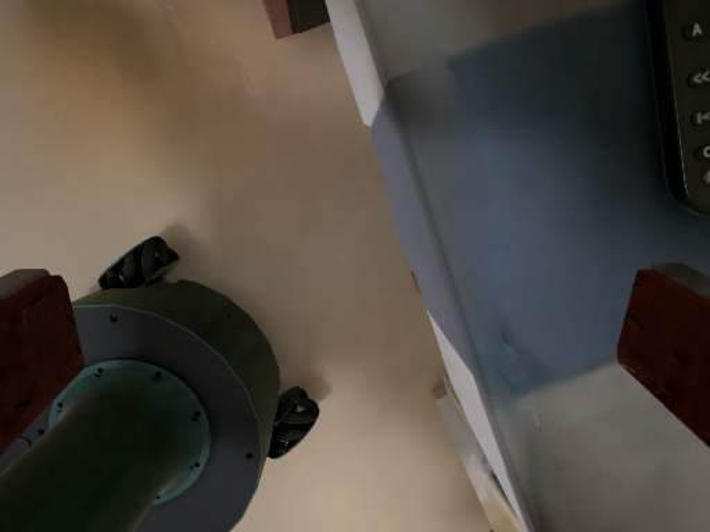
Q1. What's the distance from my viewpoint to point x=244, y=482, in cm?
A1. 73.5 cm

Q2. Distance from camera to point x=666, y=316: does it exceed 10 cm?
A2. no

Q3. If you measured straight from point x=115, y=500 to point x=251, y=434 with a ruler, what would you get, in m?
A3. 0.231 m

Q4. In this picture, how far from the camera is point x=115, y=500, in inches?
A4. 20.3 in

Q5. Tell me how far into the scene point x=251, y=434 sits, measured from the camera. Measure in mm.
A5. 720 mm

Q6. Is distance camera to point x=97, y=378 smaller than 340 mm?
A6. no

